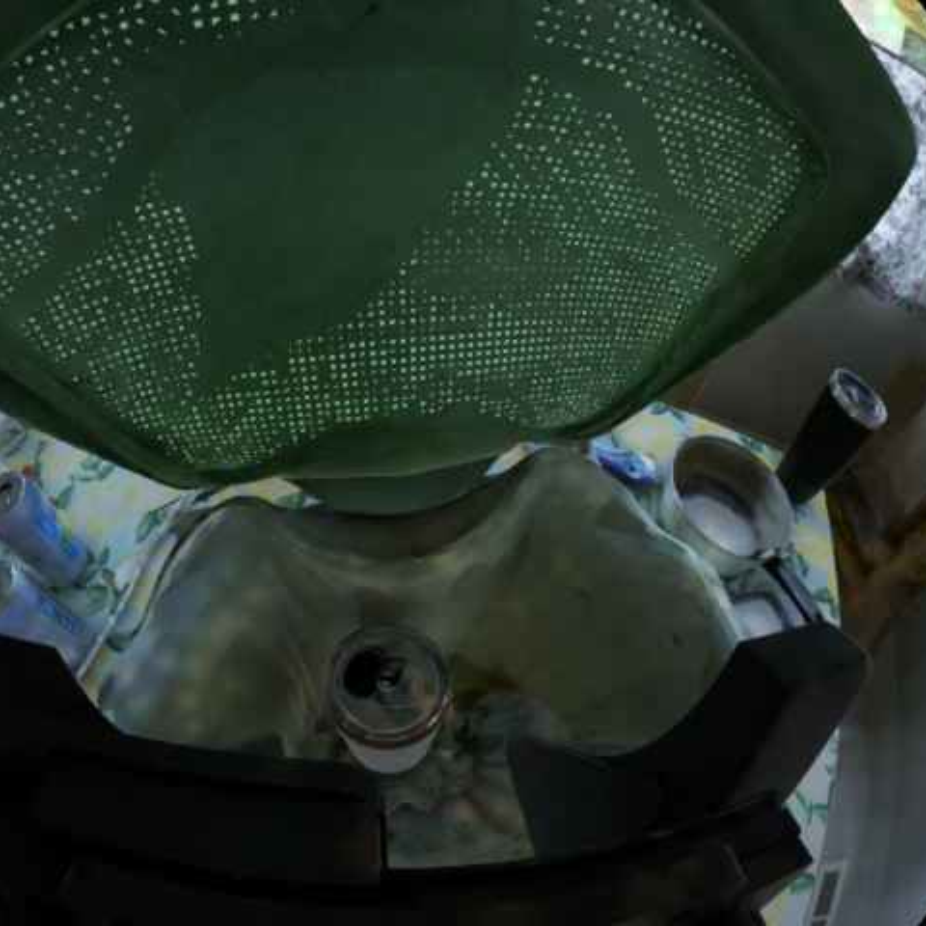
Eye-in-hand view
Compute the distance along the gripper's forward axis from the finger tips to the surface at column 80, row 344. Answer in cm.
2.5 centimetres
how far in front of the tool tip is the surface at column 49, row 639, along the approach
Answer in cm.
14.6 centimetres
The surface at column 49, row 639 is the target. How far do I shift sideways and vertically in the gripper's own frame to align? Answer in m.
left by 0.280 metres, down by 0.097 metres
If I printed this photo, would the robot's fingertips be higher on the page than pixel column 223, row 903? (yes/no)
yes
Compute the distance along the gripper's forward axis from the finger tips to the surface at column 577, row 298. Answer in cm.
5.5 centimetres
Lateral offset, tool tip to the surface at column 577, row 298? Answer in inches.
right by 2.5 inches
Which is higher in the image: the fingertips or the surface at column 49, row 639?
the surface at column 49, row 639
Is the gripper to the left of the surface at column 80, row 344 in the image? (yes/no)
no
